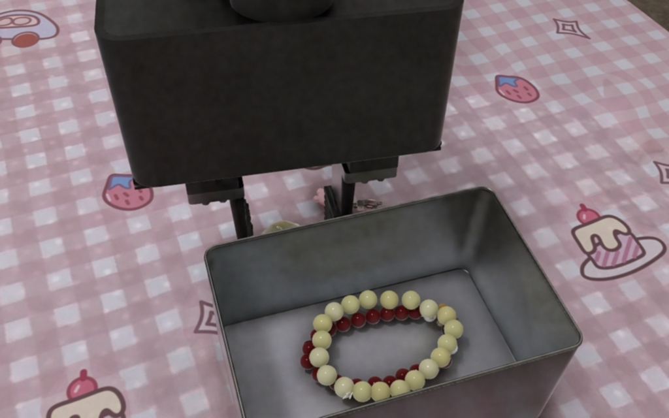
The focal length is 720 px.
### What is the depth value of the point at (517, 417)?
Roughly 339 mm.

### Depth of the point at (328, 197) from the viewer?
The point at (328, 197) sits about 373 mm away.

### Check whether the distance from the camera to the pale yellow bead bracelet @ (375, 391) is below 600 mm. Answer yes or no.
Yes

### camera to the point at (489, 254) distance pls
Roughly 375 mm from the viewpoint.

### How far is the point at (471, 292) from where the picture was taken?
Close to 397 mm.

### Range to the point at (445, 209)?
362 mm, roughly.

